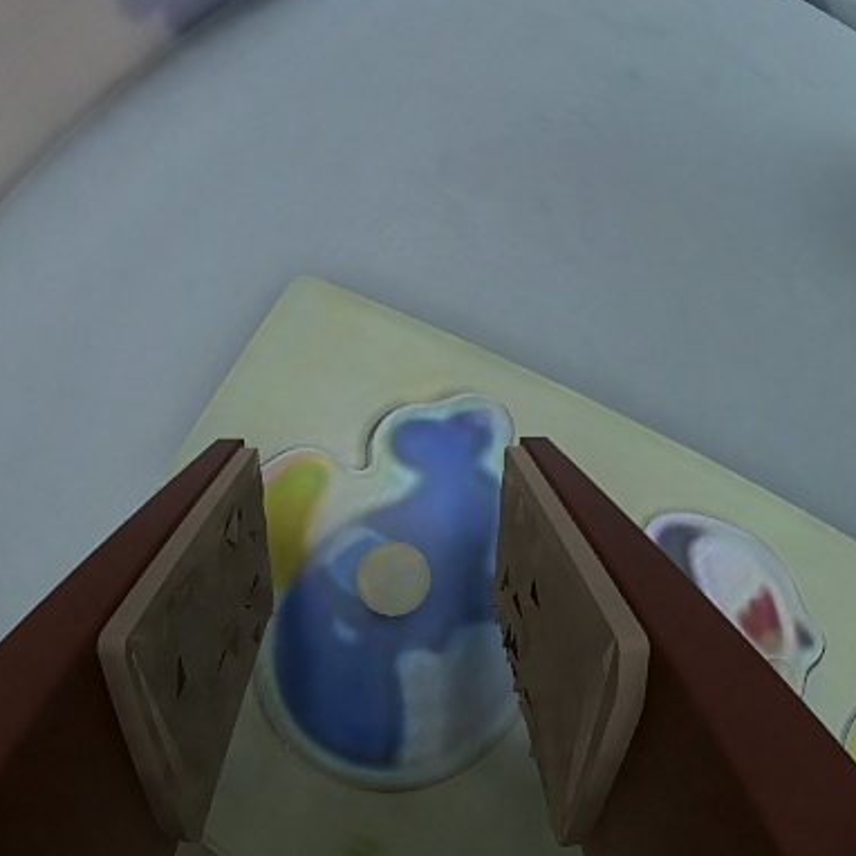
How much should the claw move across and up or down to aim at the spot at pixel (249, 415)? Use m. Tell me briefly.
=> Shift 0.027 meters to the left and 0.003 meters up.
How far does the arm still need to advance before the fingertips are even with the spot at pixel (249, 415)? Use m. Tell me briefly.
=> 0.044 meters forward.
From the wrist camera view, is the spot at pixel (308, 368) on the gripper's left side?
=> Yes.
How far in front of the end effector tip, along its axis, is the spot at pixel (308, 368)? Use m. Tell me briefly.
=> 0.050 meters or so.
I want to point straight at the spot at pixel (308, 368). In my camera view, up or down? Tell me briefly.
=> Up, in the image.
